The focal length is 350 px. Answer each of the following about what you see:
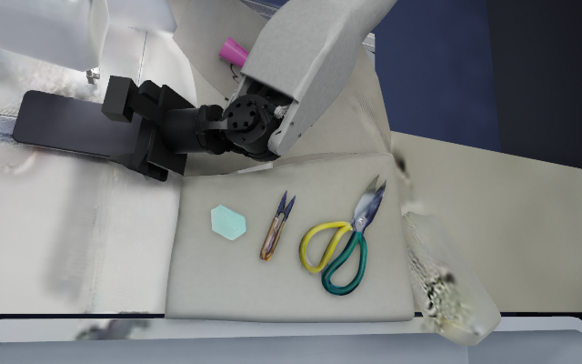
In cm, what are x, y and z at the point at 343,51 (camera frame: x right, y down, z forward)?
(6.0, -14.8, 39.3)

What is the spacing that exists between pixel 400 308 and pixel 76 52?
58.3cm

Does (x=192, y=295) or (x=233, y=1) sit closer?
(x=192, y=295)

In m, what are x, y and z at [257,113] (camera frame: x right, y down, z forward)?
(-0.036, -0.075, 0.380)

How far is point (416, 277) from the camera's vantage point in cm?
65.2

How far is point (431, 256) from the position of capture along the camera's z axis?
0.662 meters

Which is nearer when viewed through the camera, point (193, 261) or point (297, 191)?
point (193, 261)

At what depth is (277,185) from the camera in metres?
0.552

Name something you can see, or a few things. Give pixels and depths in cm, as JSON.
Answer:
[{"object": "pink cone", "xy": [233, 47], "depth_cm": 57.1}, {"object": "orange snips", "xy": [275, 243], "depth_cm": 52.2}]

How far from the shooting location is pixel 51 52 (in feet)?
1.229

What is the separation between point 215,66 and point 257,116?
26.3 cm

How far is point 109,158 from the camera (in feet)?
1.547

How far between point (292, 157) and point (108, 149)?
0.286 meters

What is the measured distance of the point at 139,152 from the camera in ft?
1.400

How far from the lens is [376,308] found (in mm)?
567

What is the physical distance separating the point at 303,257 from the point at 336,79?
0.880 feet

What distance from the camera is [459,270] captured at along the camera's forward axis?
65.8 cm

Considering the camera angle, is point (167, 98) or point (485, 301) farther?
point (485, 301)
